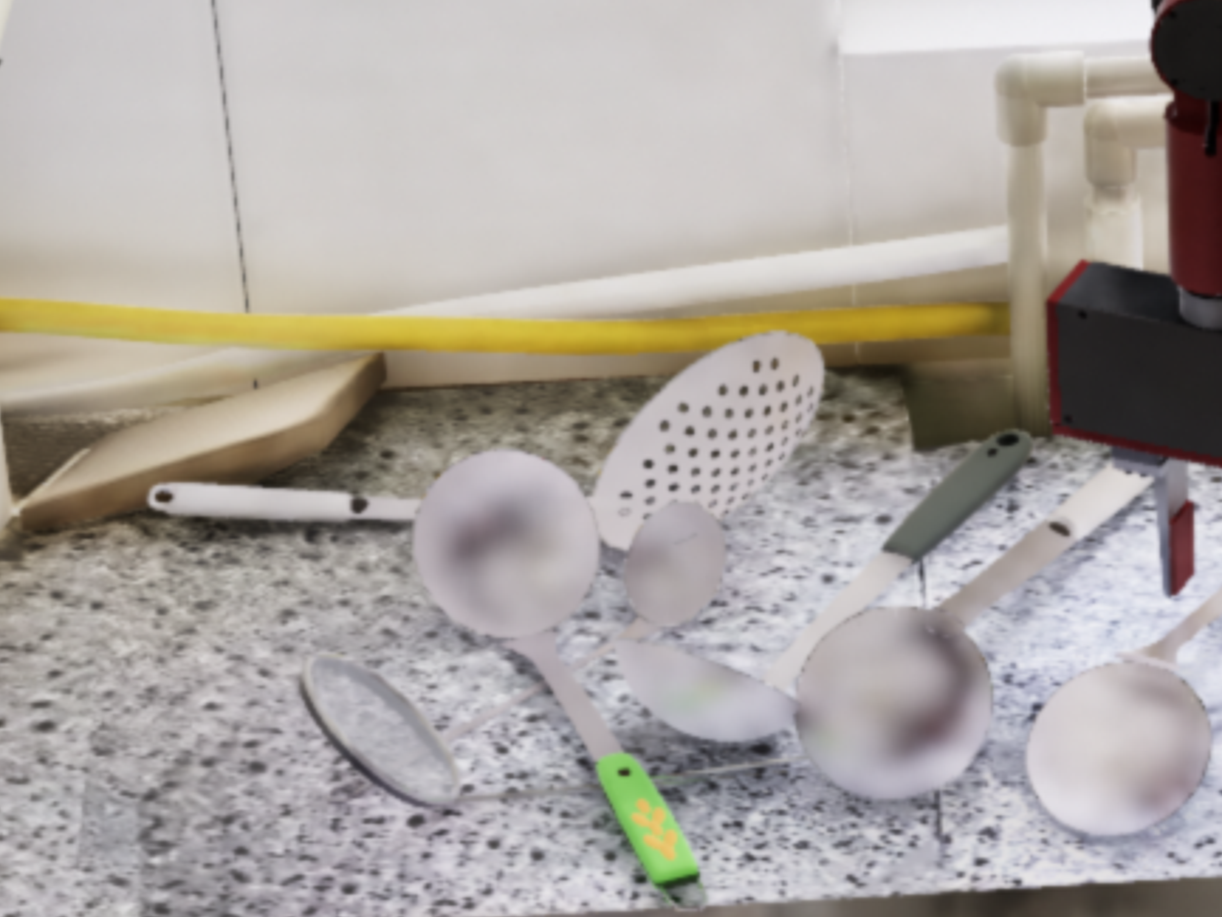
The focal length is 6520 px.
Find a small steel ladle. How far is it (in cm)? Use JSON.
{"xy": [664, 585], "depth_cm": 320.0}
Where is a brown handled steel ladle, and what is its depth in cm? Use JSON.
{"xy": [1121, 718], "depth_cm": 301.3}
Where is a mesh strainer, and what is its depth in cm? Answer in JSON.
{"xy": [382, 715], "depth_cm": 309.0}
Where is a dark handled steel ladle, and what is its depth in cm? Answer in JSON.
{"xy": [698, 698], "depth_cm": 303.5}
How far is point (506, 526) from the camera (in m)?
3.203
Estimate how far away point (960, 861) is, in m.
3.003
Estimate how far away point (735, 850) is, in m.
3.019
